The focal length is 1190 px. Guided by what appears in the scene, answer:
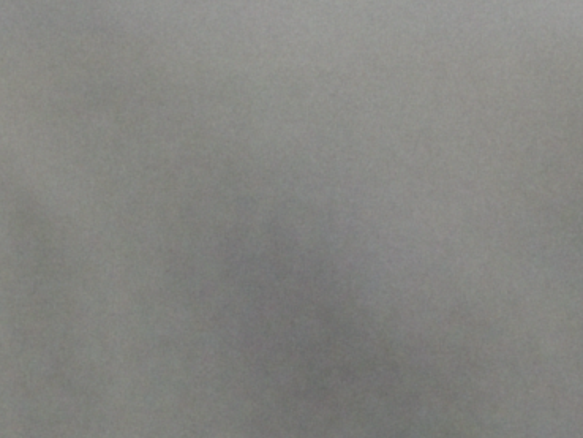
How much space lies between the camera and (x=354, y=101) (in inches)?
5.34

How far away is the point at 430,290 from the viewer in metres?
0.141

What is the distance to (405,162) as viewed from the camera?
0.450 feet

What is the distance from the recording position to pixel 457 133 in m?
0.136

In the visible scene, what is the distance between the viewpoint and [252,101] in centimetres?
13.6

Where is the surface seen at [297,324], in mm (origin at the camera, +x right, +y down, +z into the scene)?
(1, 13, 143)

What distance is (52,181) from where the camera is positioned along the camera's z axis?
0.140 meters

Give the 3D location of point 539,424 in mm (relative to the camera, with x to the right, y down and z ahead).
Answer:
(31, 25, 145)

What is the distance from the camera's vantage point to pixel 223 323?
0.144 meters

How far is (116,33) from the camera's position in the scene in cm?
13.5

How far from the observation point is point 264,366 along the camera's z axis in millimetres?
145

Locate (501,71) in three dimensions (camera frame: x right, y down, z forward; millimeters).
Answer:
(24, -17, 133)

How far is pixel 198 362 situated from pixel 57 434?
0.020 metres
